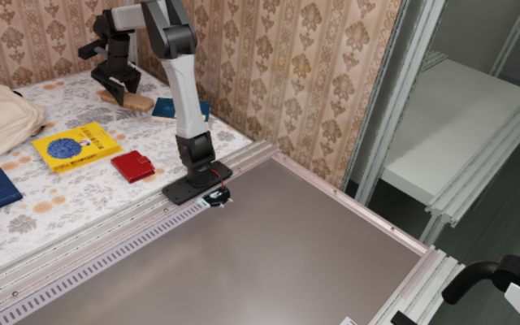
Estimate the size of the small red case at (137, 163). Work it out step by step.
Actual span ~ 8.8 cm
Opposite edges: (118, 172), (149, 159)
Apparent span = sqrt((149 - 118)**2 + (172 - 159)**2) = 34 px
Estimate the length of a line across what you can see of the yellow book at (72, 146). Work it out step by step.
Actual span ~ 18.6 cm
Opposite edges: (41, 157), (108, 134)
Apparent span = sqrt((108 - 41)**2 + (157 - 134)**2) = 71 px
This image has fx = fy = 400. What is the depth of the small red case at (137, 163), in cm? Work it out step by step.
Distance = focal length * actual span / apparent span = 400 * 8.8 / 34 = 103.5 cm
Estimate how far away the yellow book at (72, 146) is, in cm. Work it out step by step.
Distance = focal length * actual span / apparent span = 400 * 18.6 / 71 = 104.8 cm
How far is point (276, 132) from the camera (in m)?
1.25
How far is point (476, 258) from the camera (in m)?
2.03
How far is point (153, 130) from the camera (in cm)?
125.6
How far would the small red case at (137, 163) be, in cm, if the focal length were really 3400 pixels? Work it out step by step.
Distance = focal length * actual span / apparent span = 3400 * 8.8 / 34 = 880.0 cm
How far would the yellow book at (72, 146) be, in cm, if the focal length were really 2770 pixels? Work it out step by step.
Distance = focal length * actual span / apparent span = 2770 * 18.6 / 71 = 725.7 cm
